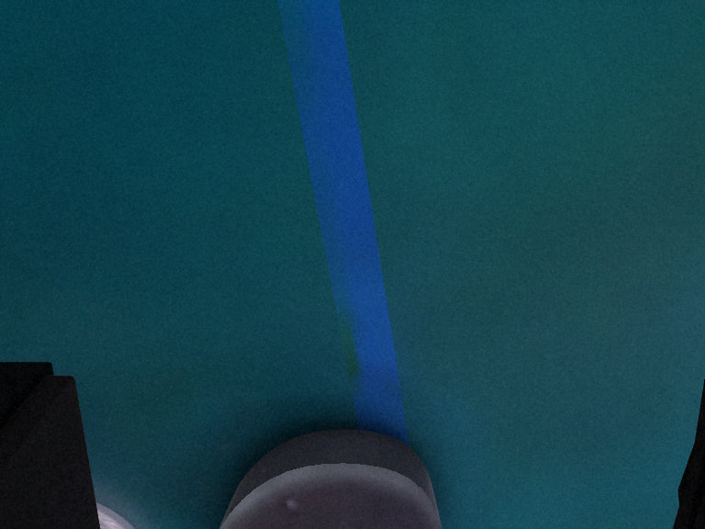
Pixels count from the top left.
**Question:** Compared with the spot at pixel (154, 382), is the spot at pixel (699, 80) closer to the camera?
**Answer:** yes

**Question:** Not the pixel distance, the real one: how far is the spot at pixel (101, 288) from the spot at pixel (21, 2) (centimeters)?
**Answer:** approx 6.8 centimeters

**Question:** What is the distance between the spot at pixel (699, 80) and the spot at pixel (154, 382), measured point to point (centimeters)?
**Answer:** Roughly 15.2 centimeters.

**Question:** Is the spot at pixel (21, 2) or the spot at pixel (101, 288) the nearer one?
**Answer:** Looks like the spot at pixel (21, 2).

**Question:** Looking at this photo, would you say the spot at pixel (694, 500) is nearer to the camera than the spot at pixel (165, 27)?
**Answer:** yes

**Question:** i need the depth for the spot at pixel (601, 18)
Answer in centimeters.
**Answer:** Around 14.4 centimeters.

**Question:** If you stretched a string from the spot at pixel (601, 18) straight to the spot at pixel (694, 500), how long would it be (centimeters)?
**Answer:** It comes to 10.5 centimeters.

